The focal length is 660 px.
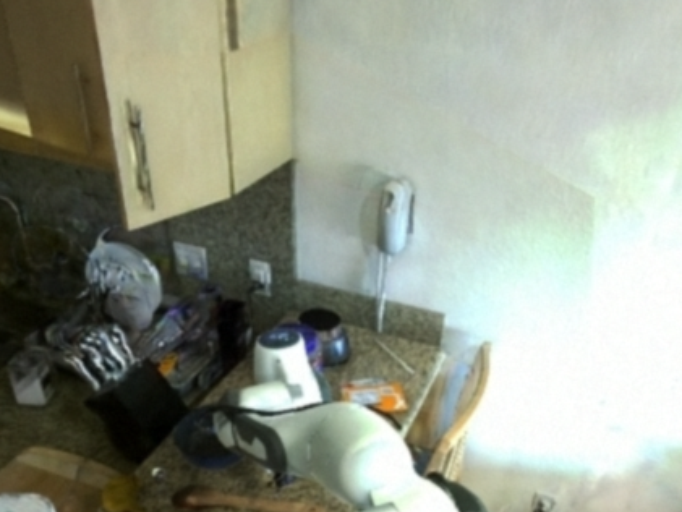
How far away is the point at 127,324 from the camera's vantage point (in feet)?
6.041

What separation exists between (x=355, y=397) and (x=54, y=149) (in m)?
0.962

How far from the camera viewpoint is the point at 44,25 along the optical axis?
1594mm

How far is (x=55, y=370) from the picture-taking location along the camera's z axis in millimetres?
1917

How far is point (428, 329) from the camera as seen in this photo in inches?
73.25

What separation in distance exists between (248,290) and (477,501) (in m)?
1.375

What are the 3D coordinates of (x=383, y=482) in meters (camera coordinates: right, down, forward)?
(0.047, 0.250, 0.703)

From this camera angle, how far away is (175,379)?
1899 mm

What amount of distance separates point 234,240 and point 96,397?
2.095 feet

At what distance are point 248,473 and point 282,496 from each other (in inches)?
4.04

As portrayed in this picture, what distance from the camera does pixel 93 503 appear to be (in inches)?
57.42

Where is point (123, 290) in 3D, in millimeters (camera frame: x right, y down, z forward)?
(-630, 111, 2012)

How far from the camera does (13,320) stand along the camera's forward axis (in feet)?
7.715

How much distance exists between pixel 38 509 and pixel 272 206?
3.537ft

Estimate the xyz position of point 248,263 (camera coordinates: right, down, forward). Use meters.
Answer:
(-0.271, 0.029, 2.026)

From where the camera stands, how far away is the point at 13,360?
5.844ft

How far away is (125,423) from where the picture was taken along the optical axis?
61.30 inches
